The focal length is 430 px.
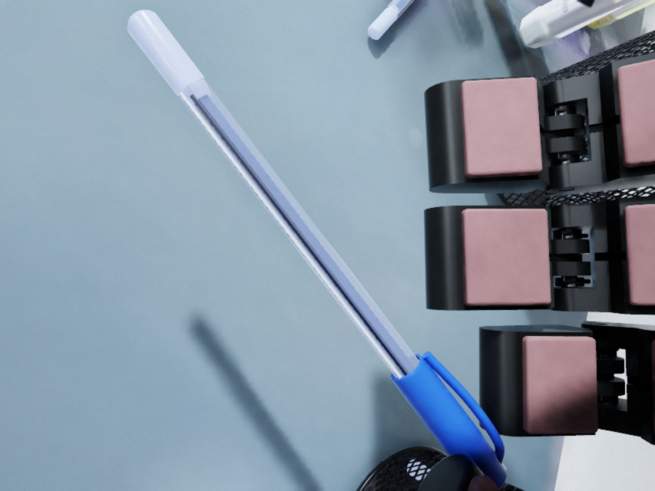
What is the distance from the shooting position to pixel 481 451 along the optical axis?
0.341ft

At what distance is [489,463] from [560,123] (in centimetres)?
8.8

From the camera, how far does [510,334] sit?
0.353 ft

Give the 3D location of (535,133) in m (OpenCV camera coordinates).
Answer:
(0.050, -0.027, 0.101)

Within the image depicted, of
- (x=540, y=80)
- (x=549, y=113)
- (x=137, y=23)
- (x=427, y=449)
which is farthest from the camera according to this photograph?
(x=540, y=80)

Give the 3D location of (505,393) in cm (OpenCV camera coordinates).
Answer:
(4.5, 3.7, 10.7)

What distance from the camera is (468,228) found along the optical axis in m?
0.10

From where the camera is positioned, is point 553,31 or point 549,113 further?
point 553,31

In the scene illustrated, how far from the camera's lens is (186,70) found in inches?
3.71

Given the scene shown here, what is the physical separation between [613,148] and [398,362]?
0.238 ft

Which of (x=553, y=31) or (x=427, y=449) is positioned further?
(x=553, y=31)

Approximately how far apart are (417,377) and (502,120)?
0.07m

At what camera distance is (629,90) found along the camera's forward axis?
0.10m

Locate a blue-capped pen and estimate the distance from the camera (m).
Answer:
(221, 131), 0.095 m

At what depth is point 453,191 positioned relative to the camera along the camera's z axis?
0.12 m

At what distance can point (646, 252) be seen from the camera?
0.317 feet

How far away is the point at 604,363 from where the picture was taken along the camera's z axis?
0.377 feet

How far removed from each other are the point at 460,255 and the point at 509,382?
1.37 inches
